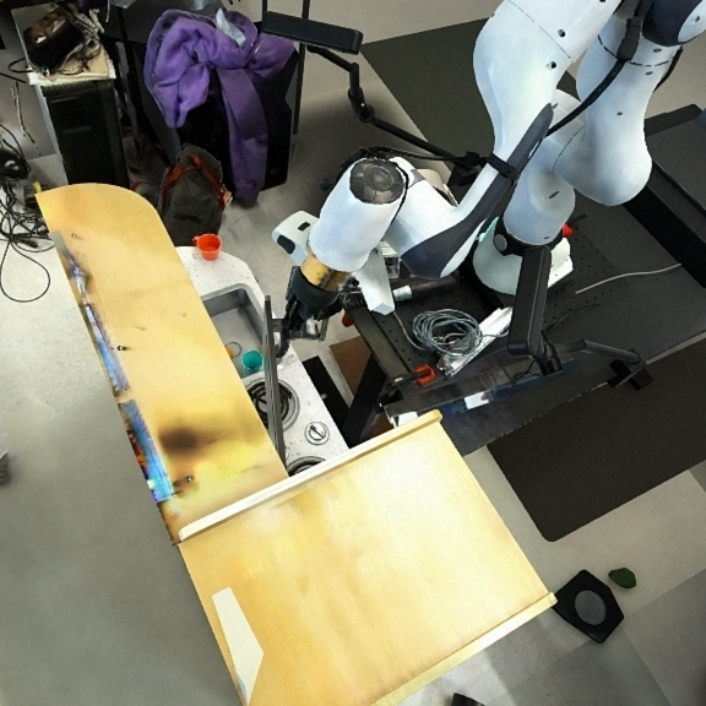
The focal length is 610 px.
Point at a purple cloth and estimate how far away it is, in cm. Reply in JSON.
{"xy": [179, 59], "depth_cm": 183.0}
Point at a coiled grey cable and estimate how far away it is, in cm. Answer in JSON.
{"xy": [460, 321], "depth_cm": 126.1}
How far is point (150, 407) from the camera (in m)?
0.841
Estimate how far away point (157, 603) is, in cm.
161.7
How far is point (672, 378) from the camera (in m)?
2.141
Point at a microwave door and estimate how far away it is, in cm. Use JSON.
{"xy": [276, 428], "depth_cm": 86.2}
